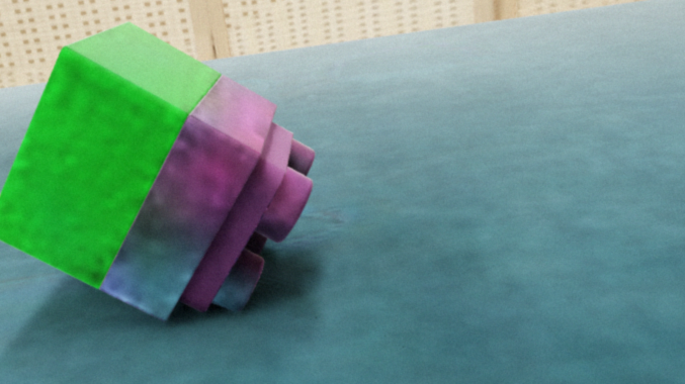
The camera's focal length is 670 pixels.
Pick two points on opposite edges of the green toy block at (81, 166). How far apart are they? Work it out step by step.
Physical size ≈ 8.0 cm
Endpoints: (31, 256), (155, 36)
Apparent size = √((155 - 31)² + (256 - 36)²) = 253 px
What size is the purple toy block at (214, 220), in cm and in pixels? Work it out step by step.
Physical size ≈ 8.0 cm
Endpoints: (163, 321), (275, 104)
Apparent size = √((275 - 163)² + (321 - 104)²) = 244 px
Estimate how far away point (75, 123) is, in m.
0.18
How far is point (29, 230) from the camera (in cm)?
19.0
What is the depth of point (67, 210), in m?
0.19
